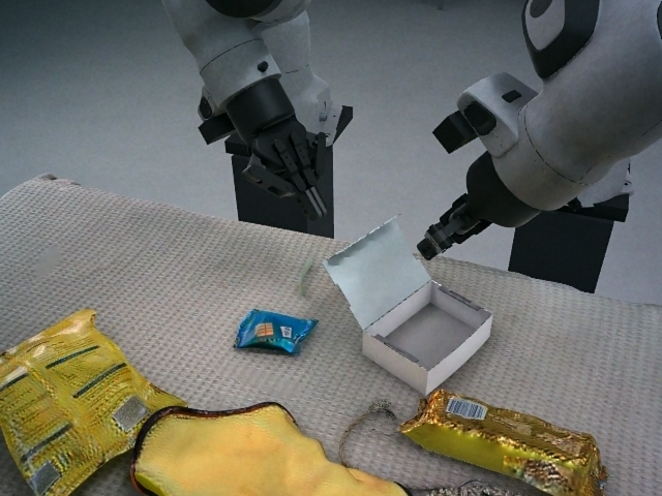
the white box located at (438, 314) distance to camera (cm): 87
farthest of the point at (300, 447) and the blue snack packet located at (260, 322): blue snack packet located at (260, 322)
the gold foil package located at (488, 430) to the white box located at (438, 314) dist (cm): 23
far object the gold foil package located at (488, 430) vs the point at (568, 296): point at (568, 296)
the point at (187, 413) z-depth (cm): 71
